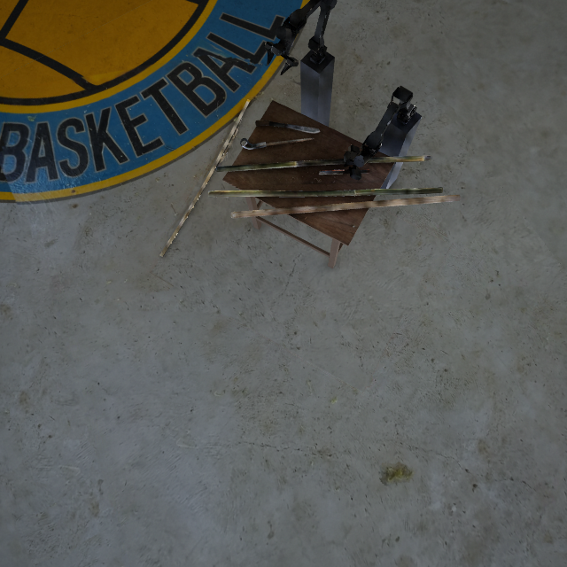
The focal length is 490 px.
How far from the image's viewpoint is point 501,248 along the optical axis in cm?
329.5

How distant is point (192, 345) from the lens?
324.2cm

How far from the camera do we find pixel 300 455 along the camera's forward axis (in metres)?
3.05

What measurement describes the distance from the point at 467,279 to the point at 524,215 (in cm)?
60.9

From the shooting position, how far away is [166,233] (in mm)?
3428

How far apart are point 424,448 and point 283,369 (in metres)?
1.00

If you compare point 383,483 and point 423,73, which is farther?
point 423,73

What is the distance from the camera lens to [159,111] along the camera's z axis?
3.65 meters

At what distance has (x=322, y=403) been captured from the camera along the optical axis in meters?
3.12

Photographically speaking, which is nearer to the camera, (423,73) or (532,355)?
(532,355)

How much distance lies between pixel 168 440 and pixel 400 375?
153.8 centimetres

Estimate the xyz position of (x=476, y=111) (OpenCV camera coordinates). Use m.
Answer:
(1.391, -1.244, 3.534)

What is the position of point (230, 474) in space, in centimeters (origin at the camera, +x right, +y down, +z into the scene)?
(-32.8, 118.9, 304.7)

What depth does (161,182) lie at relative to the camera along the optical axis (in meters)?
3.52

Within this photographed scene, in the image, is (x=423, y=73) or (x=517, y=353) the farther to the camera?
(x=423, y=73)

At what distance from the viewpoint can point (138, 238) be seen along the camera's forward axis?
342.9 centimetres

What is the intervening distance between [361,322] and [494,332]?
0.86 meters

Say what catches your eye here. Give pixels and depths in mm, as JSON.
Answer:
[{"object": "green bamboo pole", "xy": [343, 193], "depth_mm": 2568}, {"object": "light tan bamboo stick", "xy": [279, 212], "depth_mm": 2556}]
